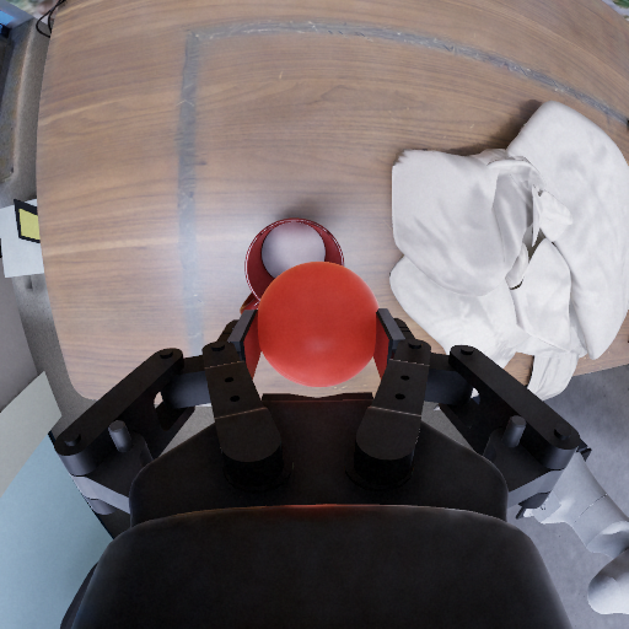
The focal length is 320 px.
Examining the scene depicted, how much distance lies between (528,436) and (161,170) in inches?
14.70

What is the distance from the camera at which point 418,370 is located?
0.282 feet

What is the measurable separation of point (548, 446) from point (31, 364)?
1992 millimetres

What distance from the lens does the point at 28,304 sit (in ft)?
3.830

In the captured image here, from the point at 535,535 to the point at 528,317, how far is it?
153.2cm

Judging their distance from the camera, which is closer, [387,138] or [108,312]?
[387,138]

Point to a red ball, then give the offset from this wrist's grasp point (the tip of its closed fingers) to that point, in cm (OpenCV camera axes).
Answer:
[322, 311], offset (0.2, -0.9, -2.3)

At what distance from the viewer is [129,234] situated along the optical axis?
32.1 cm

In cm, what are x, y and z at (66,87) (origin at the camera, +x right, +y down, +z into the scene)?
(-30.5, -27.9, 24.3)

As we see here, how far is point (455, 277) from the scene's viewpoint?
30.4 cm

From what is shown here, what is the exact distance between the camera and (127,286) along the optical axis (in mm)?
341

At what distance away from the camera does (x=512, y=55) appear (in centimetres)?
26.8

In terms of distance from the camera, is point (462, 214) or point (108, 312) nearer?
point (462, 214)

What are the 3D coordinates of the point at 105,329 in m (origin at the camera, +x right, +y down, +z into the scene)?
(-0.271, 0.020, 0.357)

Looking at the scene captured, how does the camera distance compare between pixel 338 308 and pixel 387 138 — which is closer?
pixel 338 308

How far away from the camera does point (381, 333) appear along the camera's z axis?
131 millimetres

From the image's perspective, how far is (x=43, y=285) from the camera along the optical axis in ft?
3.766

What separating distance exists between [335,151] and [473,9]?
0.293 metres
